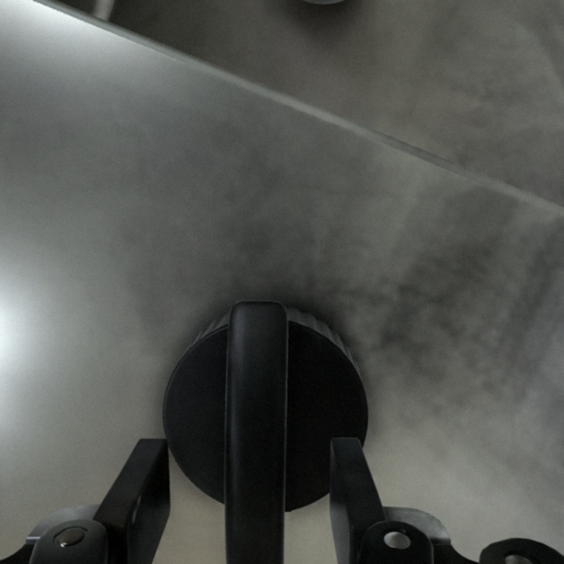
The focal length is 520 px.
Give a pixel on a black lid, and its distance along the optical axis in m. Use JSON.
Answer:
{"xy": [262, 373], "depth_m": 0.126}

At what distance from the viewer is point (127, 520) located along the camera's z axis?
98 millimetres

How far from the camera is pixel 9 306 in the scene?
189 millimetres

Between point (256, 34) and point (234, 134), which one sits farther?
point (256, 34)

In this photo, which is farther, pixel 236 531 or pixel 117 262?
pixel 117 262

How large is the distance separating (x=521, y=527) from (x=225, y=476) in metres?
0.13

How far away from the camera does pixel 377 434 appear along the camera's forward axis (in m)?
0.19

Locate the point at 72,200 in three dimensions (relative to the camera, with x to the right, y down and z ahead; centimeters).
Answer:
(-7.4, -2.8, 18.3)

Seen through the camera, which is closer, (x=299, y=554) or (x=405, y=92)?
(x=299, y=554)

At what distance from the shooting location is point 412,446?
7.62 inches

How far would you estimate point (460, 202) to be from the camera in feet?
0.59

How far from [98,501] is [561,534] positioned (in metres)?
0.18

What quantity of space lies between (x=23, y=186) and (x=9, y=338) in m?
0.06

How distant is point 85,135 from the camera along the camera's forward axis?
17.9cm

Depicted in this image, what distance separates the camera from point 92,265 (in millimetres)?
186

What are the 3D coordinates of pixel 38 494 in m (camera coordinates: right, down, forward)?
(-0.093, 0.082, 0.200)

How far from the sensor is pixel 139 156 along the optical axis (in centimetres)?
18.0

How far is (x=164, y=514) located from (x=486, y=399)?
0.12m
